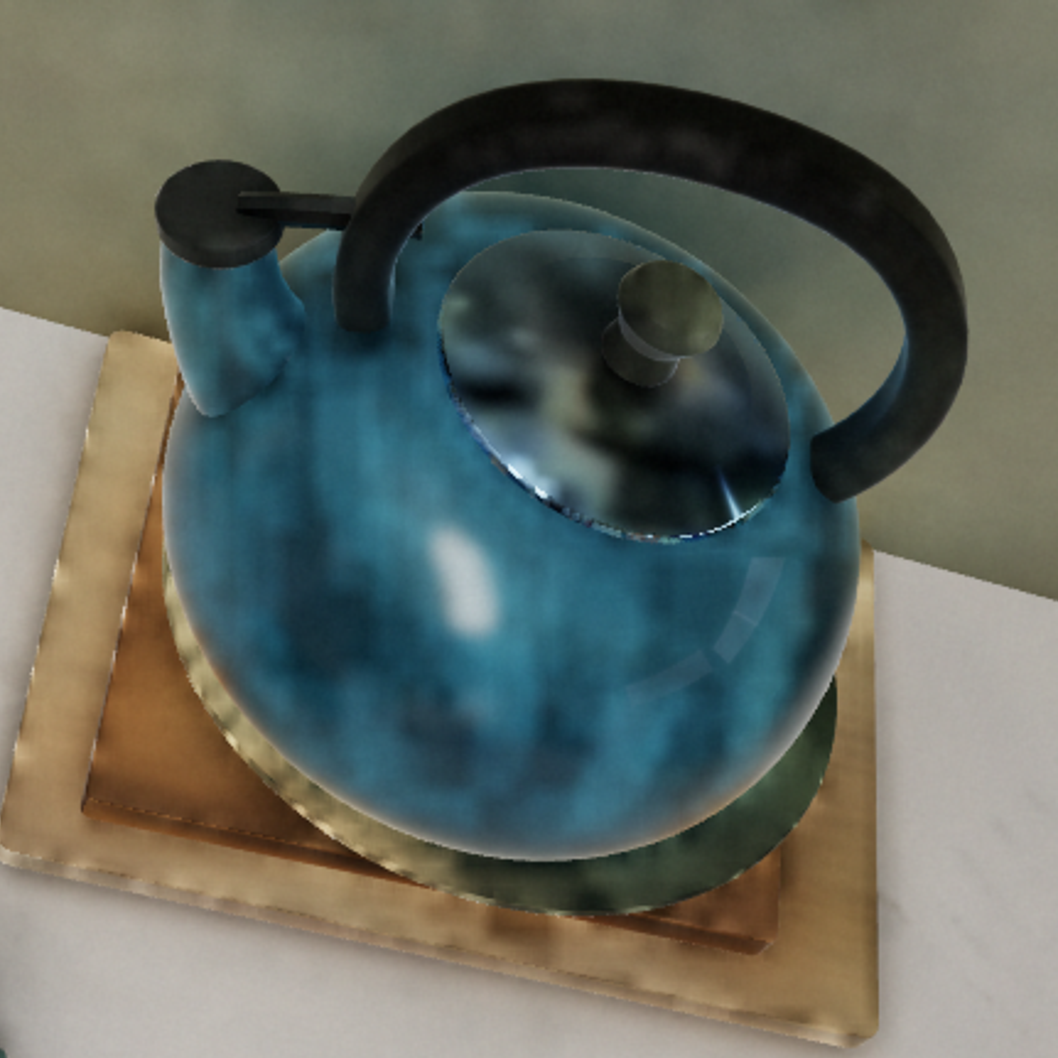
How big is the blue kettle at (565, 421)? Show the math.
Actual span: about 20.0 cm
Edge pixels: (557, 79), (576, 858)
Span in the image = sqrt((576 - 557)^2 + (858 - 79)^2) = 779 px
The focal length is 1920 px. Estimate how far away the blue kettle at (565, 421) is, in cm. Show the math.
Depth = focal length * actual span / span in the image = 1920 * 20.0 / 779 = 49.3 cm
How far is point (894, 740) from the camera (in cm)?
67.7
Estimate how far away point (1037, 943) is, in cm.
65.0
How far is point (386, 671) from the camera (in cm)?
48.1
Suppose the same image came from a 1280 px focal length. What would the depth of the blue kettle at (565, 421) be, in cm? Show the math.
Depth = focal length * actual span / span in the image = 1280 * 20.0 / 779 = 32.9 cm
